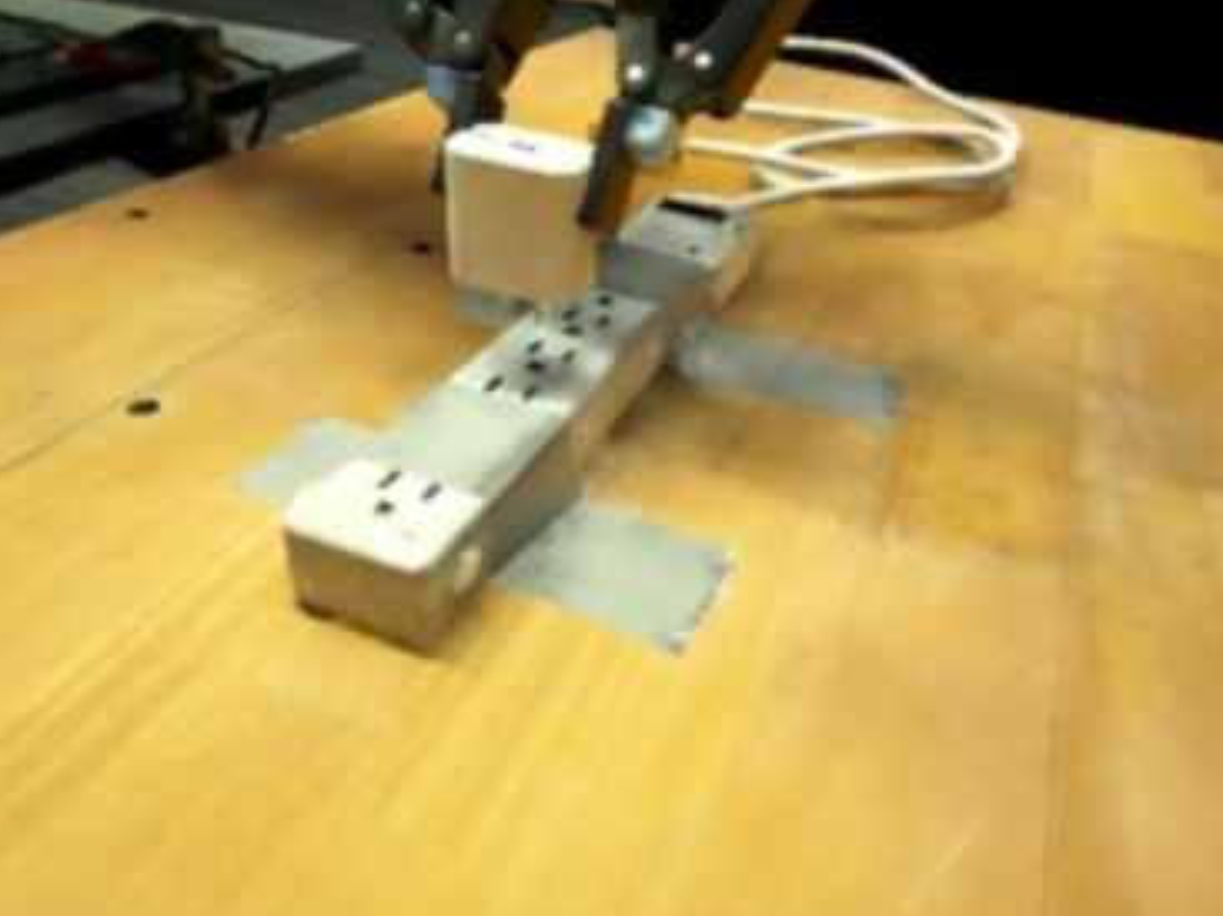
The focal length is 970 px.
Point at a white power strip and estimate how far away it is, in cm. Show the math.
Location: (339, 523)
Endpoints: (284, 515), (483, 581)
Size in pixels = √((483 - 284)² + (581 - 515)²) = 210 px
Real size ≈ 5.3 cm
Distance from the camera = focal length · real size / size in pixels = 970 · 5.3 / 210 = 24.5 cm
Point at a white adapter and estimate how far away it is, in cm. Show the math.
Location: (532, 242)
Endpoints: (519, 127), (519, 296)
Size in pixels = 296 - 127 = 169 px
Real size ≈ 4.9 cm
Distance from the camera = focal length · real size / size in pixels = 970 · 4.9 / 169 = 28.1 cm
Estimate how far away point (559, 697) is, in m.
0.239
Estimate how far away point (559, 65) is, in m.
0.770
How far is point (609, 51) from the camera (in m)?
0.827
